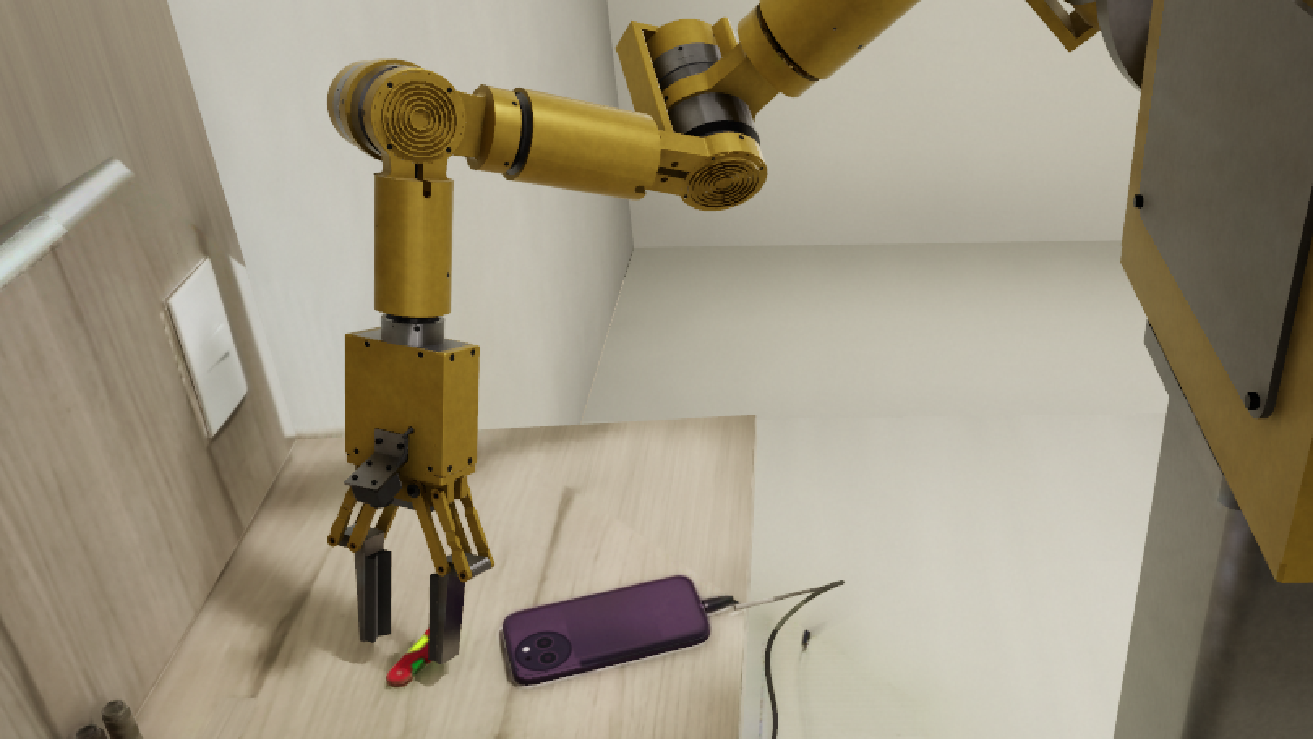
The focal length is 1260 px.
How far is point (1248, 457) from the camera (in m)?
0.531
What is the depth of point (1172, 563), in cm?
69.4
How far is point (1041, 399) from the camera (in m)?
2.728
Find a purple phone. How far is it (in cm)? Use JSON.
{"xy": [675, 606], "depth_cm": 98.6}
